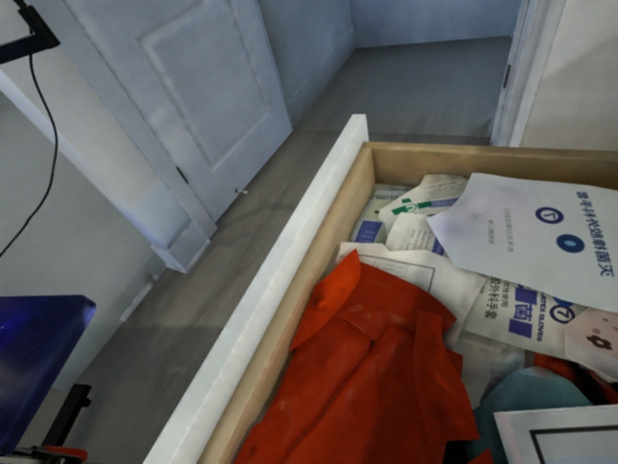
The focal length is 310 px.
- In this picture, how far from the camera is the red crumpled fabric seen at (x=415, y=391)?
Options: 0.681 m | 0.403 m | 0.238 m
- 0.238 m
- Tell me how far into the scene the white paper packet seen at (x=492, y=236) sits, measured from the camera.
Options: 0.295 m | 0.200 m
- 0.295 m
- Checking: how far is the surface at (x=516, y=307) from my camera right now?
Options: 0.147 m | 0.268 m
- 0.268 m
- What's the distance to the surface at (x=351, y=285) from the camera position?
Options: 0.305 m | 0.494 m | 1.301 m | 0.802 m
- 0.305 m
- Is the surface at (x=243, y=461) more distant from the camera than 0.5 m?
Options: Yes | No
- No
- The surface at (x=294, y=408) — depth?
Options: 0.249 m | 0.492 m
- 0.249 m
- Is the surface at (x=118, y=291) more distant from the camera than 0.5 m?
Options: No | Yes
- Yes
